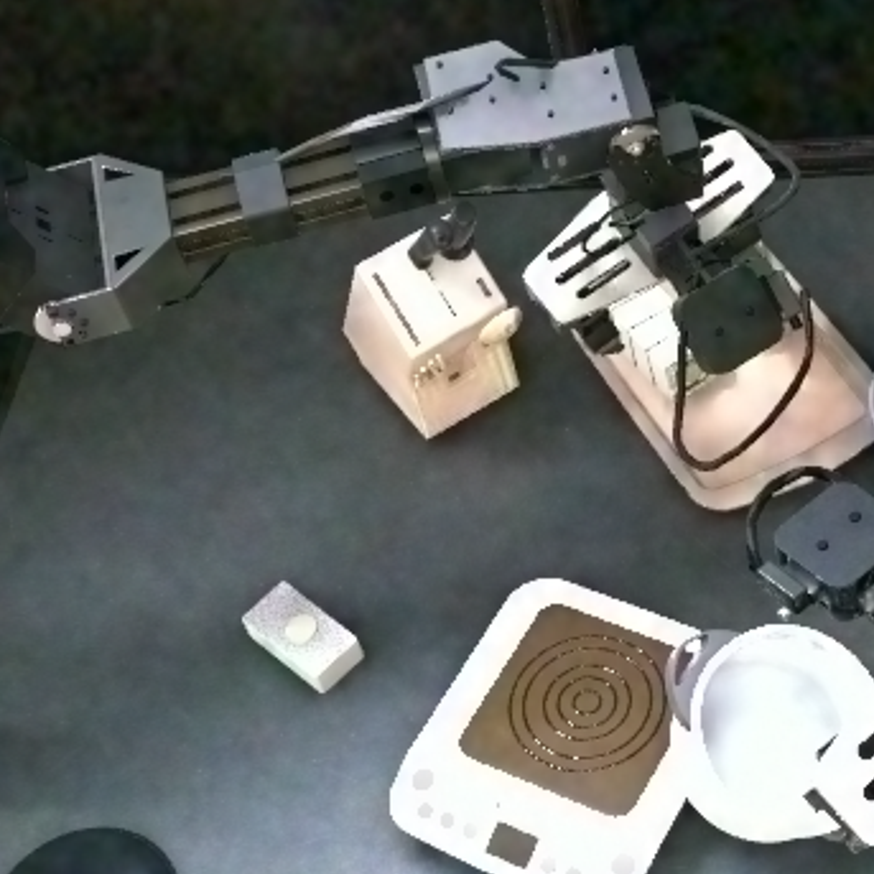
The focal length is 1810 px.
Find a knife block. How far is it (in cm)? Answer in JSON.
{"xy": [386, 307], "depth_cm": 108.8}
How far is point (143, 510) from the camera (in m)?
1.188
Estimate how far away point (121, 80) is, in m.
1.269
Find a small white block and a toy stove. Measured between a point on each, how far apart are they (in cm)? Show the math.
Small white block: at (314, 630), depth: about 109.0 cm
Toy stove: at (551, 668), depth: about 103.8 cm
Offset in the image plane: about 14.7 cm
Depth offset = 109.0 - 103.8 = 5.2 cm
Straight-line distance = sqrt(offset in the image plane^2 + depth offset^2) = sqrt(14.7^2 + 5.2^2) = 15.6 cm
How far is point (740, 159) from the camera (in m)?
1.029
